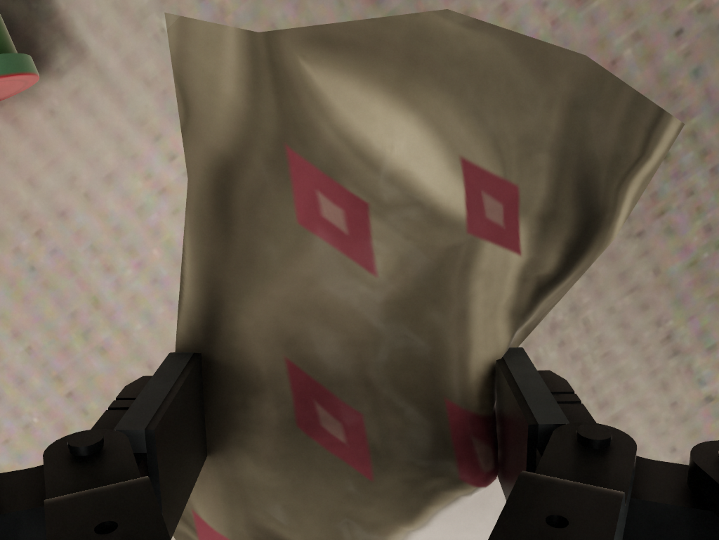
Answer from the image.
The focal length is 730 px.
How far away from the viewer does the surface at (614, 188) sit?
about 141 mm

What's the depth to the surface at (416, 415)?
about 133 mm

Depth estimate for the surface at (451, 378), please.
about 133 mm

please estimate depth for the surface at (424, 436)
about 134 mm

